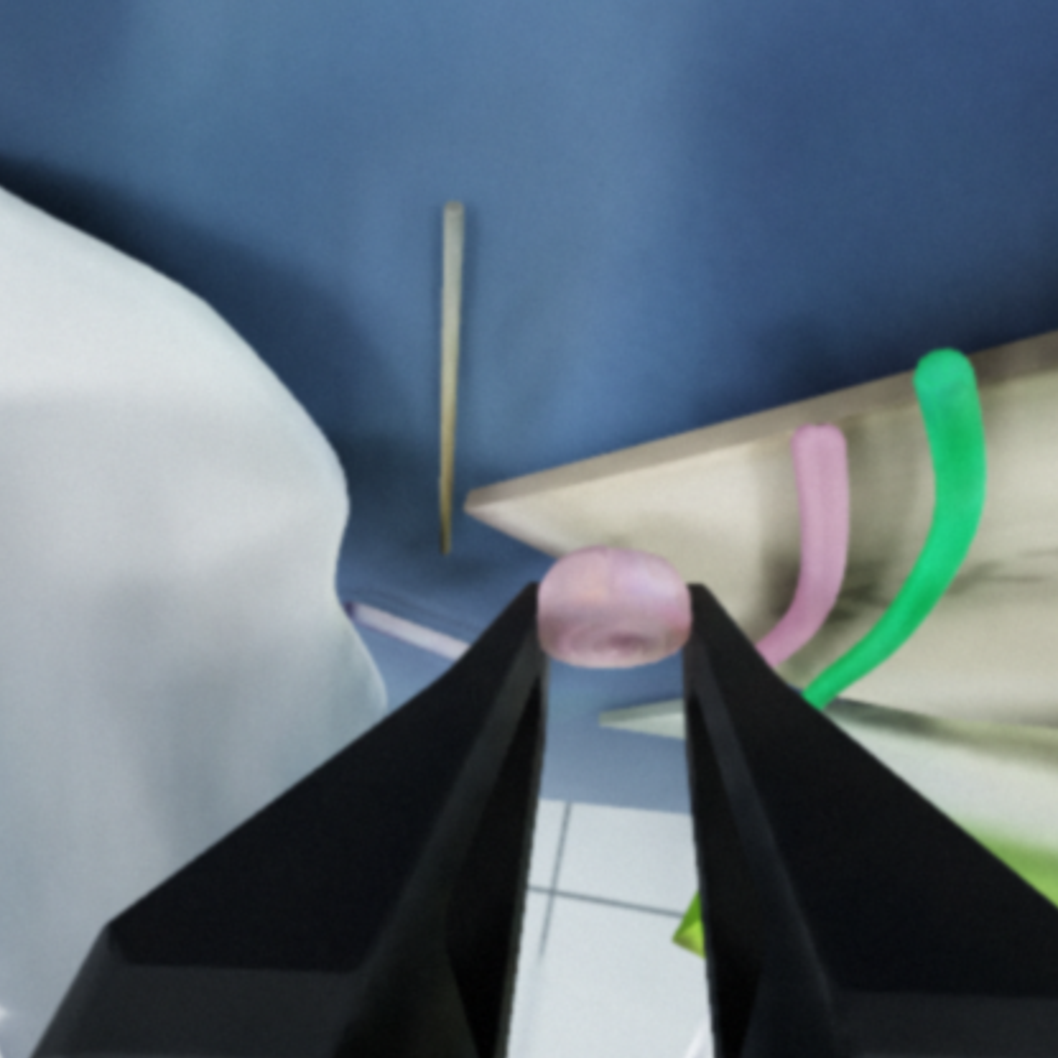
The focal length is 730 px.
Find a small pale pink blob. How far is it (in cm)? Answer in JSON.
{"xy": [625, 592], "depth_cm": 9.8}
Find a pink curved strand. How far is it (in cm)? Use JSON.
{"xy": [811, 442], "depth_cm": 8.8}
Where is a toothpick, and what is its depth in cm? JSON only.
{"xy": [455, 299], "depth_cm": 9.2}
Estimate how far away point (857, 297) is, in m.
0.08
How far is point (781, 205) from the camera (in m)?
0.08
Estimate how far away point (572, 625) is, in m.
0.10
